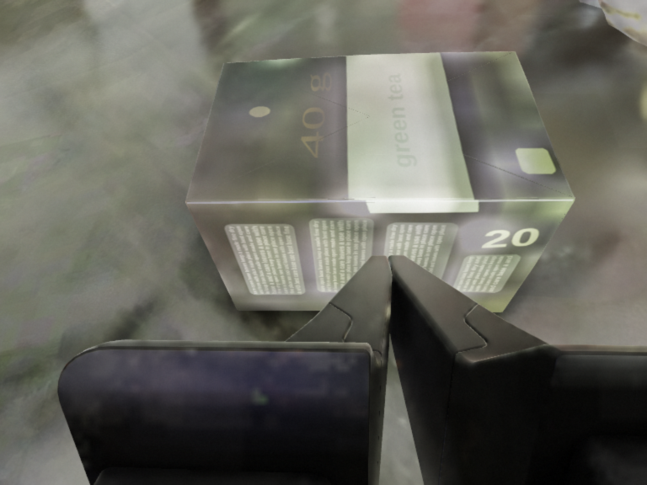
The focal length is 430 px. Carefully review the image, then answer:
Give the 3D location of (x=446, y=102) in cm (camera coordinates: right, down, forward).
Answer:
(4.8, -5.5, 16.8)

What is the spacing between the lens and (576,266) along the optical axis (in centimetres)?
22.3

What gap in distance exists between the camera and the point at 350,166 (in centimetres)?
15.1

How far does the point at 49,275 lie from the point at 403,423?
201mm

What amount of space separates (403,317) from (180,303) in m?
0.163

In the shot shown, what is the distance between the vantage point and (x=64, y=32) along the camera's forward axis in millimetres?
396

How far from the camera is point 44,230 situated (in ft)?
0.839

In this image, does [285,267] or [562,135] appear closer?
[285,267]

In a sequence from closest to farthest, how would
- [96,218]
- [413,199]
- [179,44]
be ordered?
[413,199] < [96,218] < [179,44]

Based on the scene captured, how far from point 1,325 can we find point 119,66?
0.763ft

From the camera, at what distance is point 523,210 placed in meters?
0.144

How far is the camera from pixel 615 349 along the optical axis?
35 millimetres

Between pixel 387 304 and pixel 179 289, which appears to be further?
pixel 179 289

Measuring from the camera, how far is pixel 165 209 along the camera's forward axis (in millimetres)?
261

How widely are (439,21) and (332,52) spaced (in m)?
0.102

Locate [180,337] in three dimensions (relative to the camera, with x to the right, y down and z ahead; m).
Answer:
(-0.070, 0.046, 0.211)

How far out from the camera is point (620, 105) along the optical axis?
0.973 feet
